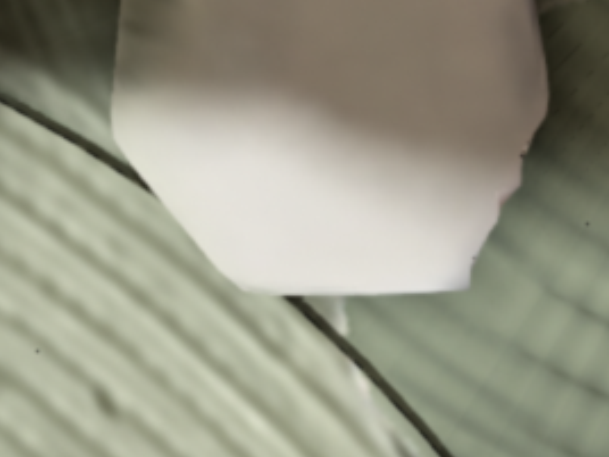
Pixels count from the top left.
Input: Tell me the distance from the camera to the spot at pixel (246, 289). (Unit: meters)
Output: about 0.146m
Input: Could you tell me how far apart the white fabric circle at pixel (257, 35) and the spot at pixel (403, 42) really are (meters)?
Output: about 0.015m
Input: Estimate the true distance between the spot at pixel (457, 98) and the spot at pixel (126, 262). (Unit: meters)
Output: about 0.041m
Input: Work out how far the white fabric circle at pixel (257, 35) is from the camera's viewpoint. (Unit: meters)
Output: about 0.140m
